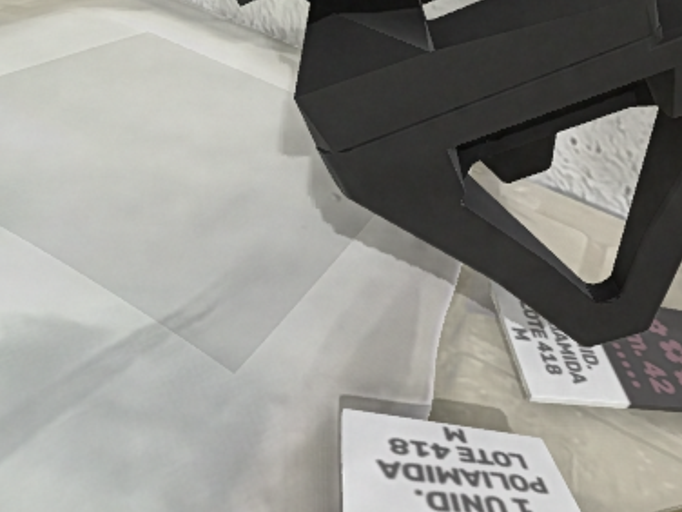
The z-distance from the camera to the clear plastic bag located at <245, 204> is 17 centimetres.
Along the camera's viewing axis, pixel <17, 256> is 13 centimetres out.
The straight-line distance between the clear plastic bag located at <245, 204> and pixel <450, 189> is 9 centimetres.
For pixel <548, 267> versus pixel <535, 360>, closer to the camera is pixel <548, 267>.
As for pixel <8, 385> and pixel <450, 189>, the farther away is pixel <8, 385>.
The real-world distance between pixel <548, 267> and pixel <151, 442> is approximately 8 centimetres.
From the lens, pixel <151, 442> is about 11 centimetres away.
